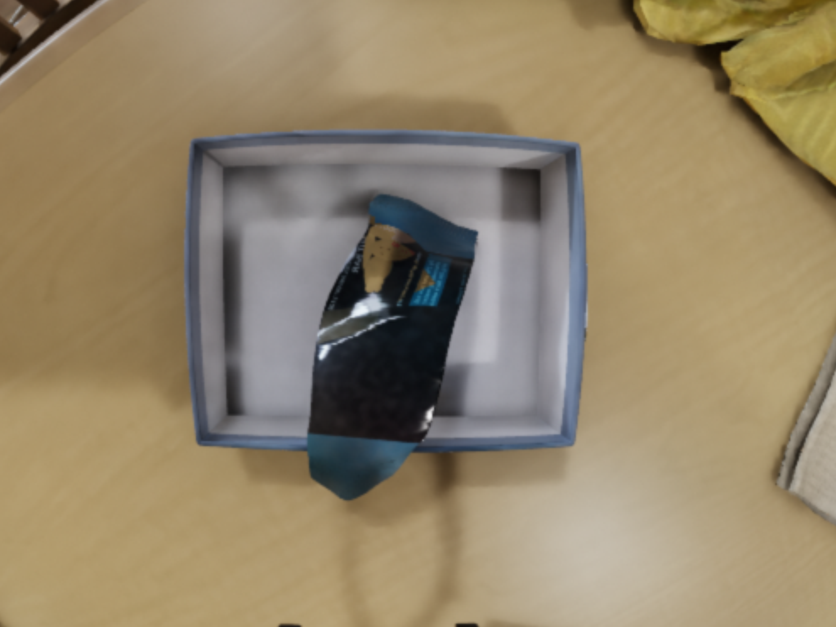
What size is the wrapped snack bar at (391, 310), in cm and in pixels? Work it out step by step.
Real size ≈ 13.6 cm
Opposite edges: (342, 500), (419, 204)
Size in the image = √((419 - 342)² + (500 - 204)²) = 306 px
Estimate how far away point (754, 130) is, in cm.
29.1
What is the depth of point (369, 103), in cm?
29.0
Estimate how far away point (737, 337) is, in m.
0.311
